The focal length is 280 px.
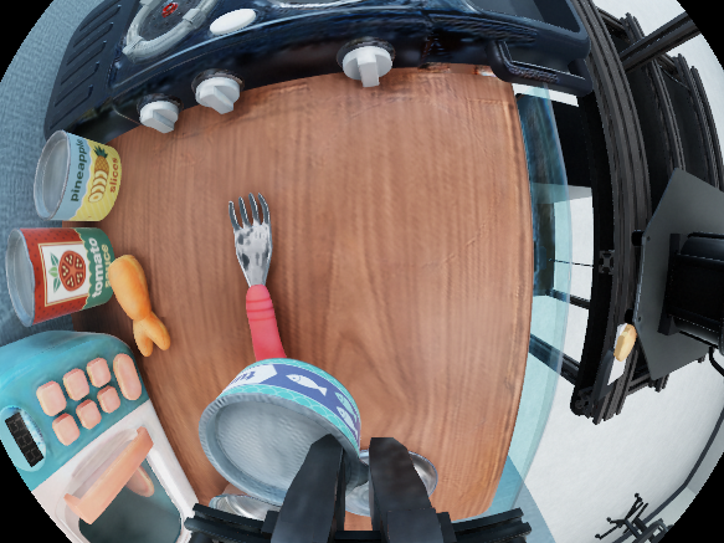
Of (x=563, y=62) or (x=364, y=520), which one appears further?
(x=364, y=520)

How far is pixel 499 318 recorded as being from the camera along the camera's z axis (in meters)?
0.166

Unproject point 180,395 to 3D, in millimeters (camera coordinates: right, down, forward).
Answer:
(-144, 100, 176)

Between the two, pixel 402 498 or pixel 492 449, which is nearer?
pixel 402 498

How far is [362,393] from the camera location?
17.2 cm

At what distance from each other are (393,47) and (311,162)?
0.278 feet

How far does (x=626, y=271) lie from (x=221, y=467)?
0.293 meters

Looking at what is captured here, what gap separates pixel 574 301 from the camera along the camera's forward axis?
57.5cm

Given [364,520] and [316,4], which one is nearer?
[316,4]

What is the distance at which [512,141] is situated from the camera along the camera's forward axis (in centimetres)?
15.2

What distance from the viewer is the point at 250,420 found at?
92mm

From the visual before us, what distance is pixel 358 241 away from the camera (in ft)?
0.527

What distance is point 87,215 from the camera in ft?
0.454

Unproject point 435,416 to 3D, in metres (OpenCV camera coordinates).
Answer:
(0.051, 0.103, 0.175)

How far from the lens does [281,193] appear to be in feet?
0.517

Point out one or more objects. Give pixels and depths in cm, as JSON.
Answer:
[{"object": "red handled fork", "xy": [258, 316], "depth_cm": 15.2}, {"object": "orange toy", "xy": [147, 323], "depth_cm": 15.7}, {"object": "stove knob", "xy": [150, 112], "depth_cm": 12.1}, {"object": "tomato sauce can", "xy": [62, 265], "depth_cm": 10.9}]

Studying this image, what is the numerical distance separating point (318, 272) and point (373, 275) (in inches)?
1.26

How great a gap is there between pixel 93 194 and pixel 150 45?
112mm
